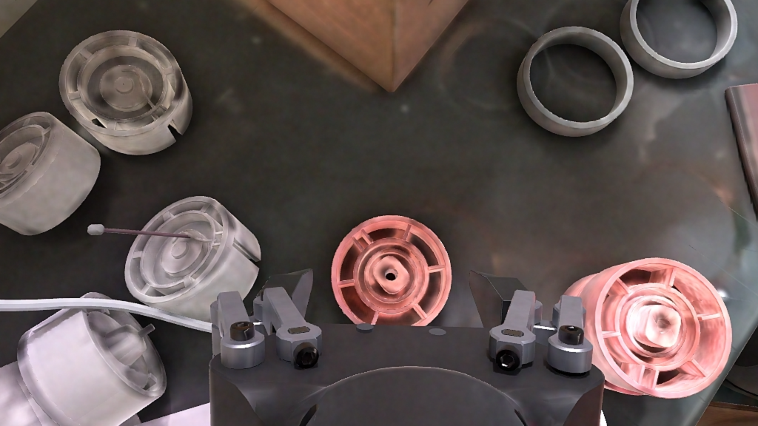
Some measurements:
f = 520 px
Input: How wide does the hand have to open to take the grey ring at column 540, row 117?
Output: 5.9 cm.
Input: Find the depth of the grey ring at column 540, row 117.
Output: 26.5 cm.
